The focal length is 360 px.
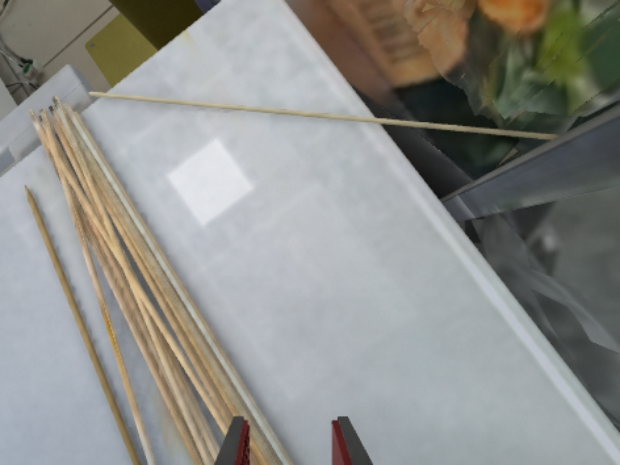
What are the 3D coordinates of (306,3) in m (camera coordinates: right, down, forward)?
(-0.004, -0.171, 0.266)

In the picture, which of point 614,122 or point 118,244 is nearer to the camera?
point 614,122

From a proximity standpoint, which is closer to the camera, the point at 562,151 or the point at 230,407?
the point at 562,151

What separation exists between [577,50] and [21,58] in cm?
171.2

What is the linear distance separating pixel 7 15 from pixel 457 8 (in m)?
1.77

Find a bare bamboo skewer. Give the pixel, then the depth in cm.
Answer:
[101,378], 23.5 cm

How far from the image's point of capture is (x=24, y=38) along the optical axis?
4.089ft

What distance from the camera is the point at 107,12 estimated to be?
1.22 metres

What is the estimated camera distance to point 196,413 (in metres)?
0.23

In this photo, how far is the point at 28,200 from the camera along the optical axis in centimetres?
24.2

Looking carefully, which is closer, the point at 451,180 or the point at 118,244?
the point at 118,244

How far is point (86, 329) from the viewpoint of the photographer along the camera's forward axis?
0.783 feet

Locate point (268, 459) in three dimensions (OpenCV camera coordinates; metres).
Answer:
(-0.026, 0.137, 0.222)

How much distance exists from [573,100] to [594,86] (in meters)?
0.01

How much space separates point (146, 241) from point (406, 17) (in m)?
0.24

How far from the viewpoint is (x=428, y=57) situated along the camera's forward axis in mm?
255

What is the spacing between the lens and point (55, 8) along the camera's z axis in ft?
4.06

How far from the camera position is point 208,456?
0.22 m
